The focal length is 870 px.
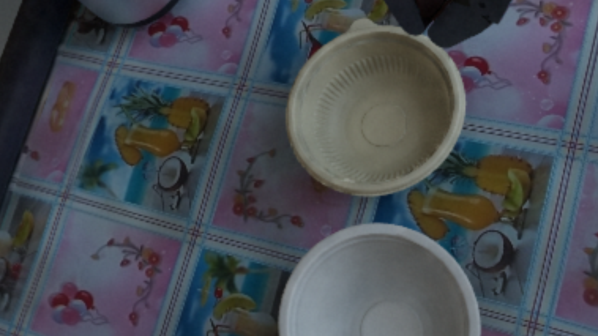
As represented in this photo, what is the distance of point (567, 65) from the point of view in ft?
2.447

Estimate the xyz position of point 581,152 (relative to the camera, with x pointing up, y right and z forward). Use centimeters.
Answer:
(1.3, 22.0, 72.4)

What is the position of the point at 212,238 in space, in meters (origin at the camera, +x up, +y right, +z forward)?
(-0.065, -0.080, 0.802)

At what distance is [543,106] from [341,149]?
0.553 feet

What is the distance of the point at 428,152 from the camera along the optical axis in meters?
0.751

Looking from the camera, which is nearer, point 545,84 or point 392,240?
point 392,240

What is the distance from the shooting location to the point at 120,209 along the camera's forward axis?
0.841m

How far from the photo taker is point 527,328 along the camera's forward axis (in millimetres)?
701

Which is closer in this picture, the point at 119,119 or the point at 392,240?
the point at 392,240

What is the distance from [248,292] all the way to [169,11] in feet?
0.999

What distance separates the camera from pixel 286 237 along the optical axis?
2.560 feet

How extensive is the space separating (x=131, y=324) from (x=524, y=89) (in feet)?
1.319

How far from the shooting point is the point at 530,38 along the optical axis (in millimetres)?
761

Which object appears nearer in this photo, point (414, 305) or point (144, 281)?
point (414, 305)

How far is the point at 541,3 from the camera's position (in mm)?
767

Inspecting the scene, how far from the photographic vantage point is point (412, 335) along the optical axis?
0.723 metres

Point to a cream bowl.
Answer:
[352,85]

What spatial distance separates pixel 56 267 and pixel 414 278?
350mm
